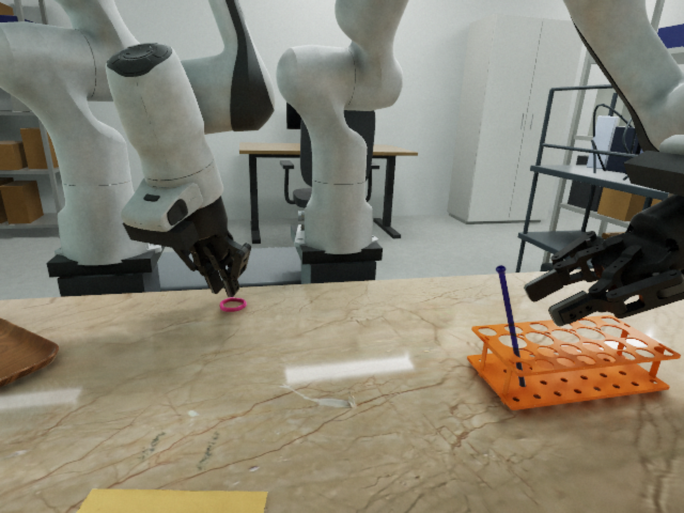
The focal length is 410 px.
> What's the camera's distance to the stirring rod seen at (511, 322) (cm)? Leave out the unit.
43.9
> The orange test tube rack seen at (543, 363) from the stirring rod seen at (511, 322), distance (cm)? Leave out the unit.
11.7
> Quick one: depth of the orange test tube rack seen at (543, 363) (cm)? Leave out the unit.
51.1
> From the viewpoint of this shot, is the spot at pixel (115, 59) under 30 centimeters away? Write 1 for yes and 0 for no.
0
